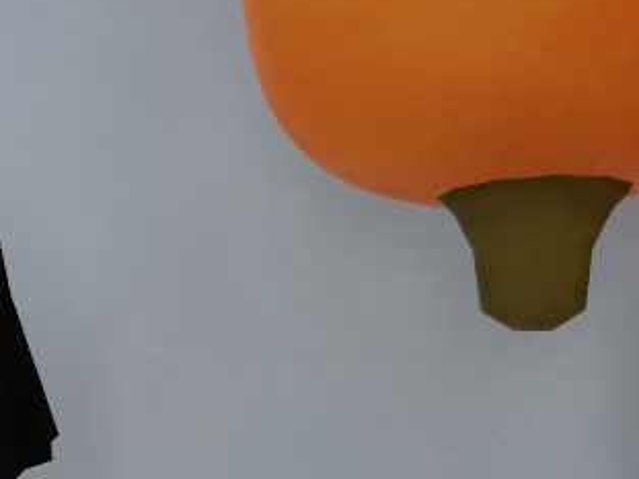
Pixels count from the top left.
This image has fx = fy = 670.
[request] How far is point x=467, y=274 from me, looking through this camera? Measure in centimeters.
[reply] approx. 8.8cm
[request] dist point x=337, y=202 to point x=467, y=274? Measure in centimeters.
[reply] approx. 2.0cm
[request] What's the depth to point x=23, y=278? Measure in centimeters.
[reply] approx. 9.2cm
